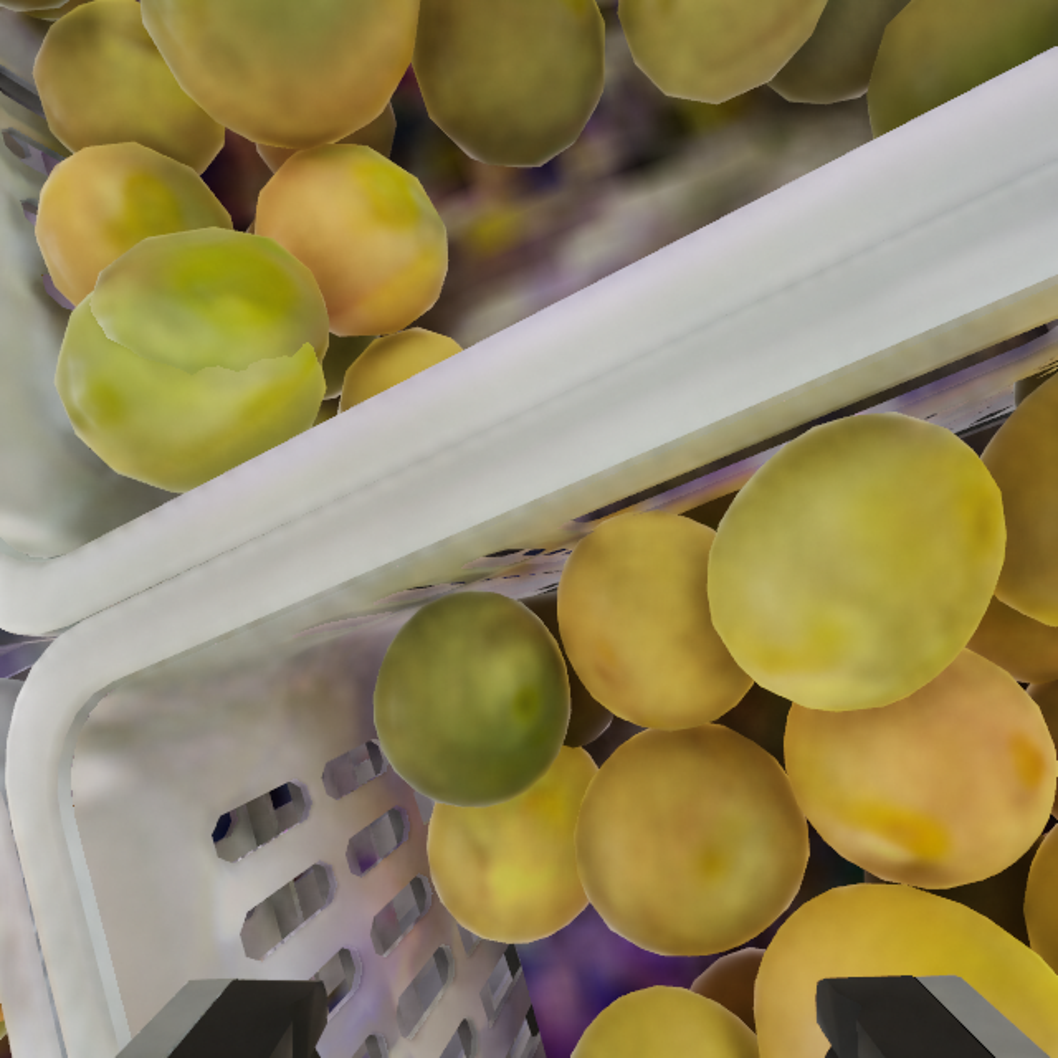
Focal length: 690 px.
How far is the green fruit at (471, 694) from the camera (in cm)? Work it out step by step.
True size ≈ 5.6 cm
Endpoints: (471, 590), (471, 806)
Size in pixels = 806 - 590 = 216 px
Distance from the camera = focal length * true size / size in pixels = 690 * 5.6 / 216 = 17.9 cm
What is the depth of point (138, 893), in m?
0.14
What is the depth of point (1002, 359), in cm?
15.9
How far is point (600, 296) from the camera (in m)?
0.11
